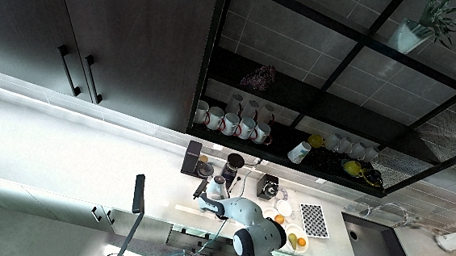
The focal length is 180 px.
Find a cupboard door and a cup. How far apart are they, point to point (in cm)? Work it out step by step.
Cupboard door: at (85, 209), depth ~ 133.9 cm
Cup: at (302, 148), depth ~ 98.2 cm
Difference in the image plane ~ 151.8 cm
Depth difference = 133.9 - 98.2 = 35.7 cm
Straight-line distance = sqrt(difference in the image plane**2 + depth difference**2) = sqrt(151.8**2 + 35.7**2) = 155.9 cm
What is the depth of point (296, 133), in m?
1.245
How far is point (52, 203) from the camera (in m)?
1.346
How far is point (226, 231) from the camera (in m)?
1.350
